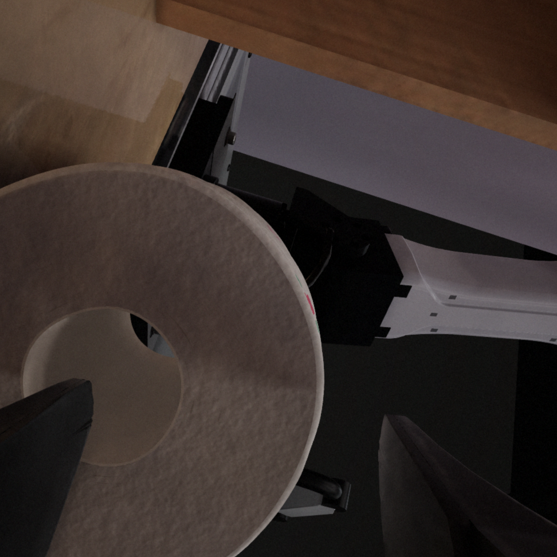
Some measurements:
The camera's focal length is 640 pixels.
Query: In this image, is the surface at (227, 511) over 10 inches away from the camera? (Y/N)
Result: N
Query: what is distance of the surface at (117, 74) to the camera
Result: ~10.6 inches
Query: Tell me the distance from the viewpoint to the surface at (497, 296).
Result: ~17.8 inches
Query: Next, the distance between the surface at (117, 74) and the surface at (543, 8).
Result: ~8.8 inches
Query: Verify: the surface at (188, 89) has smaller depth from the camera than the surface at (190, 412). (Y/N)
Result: N
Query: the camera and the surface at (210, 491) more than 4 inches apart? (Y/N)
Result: Y
